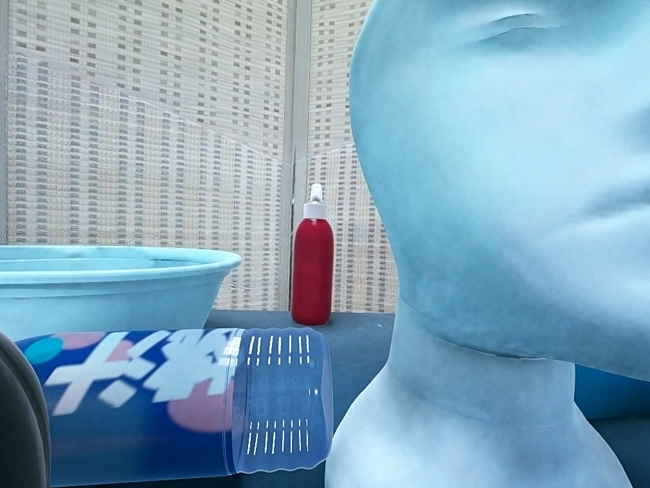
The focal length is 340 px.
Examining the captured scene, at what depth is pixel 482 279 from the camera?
0.305ft

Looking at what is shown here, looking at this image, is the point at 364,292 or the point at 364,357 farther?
the point at 364,292

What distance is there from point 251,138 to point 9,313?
0.581 meters

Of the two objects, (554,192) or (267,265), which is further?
(267,265)

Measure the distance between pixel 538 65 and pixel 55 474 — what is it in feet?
0.753

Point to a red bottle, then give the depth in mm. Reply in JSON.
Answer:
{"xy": [305, 293], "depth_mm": 427}

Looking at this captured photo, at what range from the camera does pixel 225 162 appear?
67.8cm

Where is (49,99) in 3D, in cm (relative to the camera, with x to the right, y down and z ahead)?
(-44.1, -23.1, 54.1)

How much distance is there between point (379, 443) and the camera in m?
0.142

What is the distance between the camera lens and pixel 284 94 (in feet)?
2.426

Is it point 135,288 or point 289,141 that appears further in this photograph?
point 289,141

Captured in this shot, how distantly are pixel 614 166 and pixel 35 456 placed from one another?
14.8cm

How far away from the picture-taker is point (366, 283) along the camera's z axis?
0.691 meters

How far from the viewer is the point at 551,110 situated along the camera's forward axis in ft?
0.290

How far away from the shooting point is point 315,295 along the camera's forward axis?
426 millimetres

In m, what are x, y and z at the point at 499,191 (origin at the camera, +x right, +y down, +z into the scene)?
(0.045, -0.013, 0.086)

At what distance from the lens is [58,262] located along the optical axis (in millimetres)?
366

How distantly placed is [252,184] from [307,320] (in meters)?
0.380
